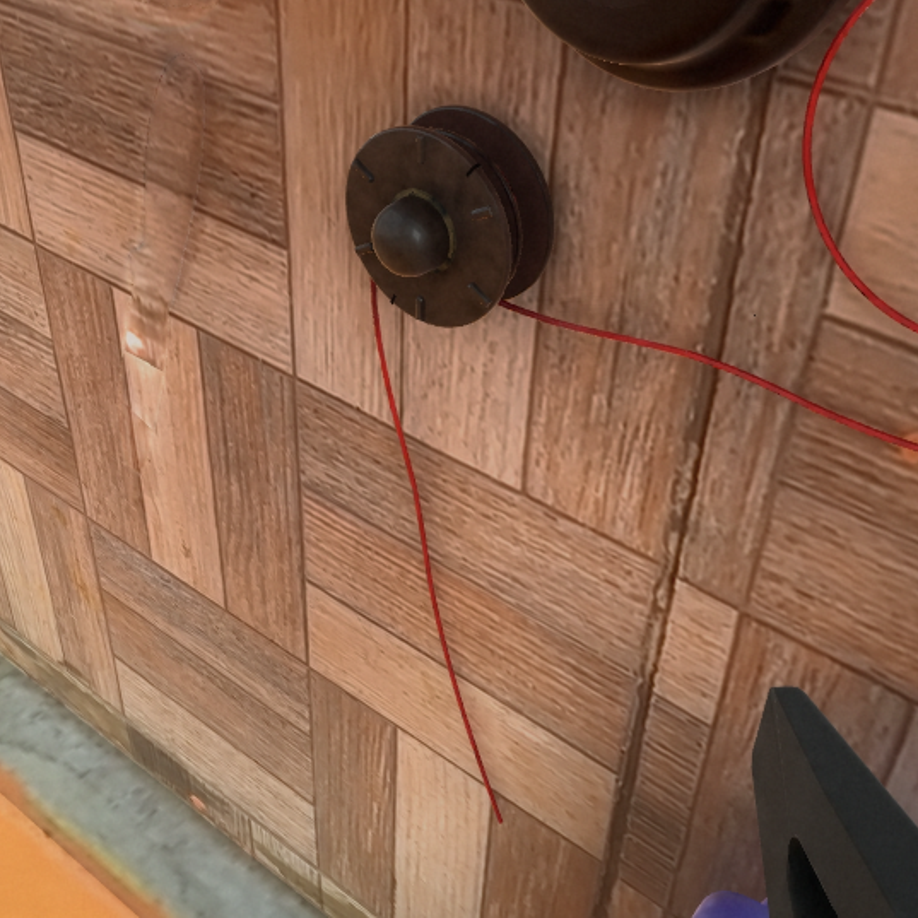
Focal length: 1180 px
For the dark trimmer spool, what's the left/right correction for the gripper? Tell me briefly.
Should be 0.8 inches to the right.
In this picture, the spot at (607, 587) is left of the gripper or right? Answer in a sentence.
That's right.
Is the gripper going to be short of the dark trimmer spool even after moving 3 inches in the direction it points? Reply YES or NO.
YES
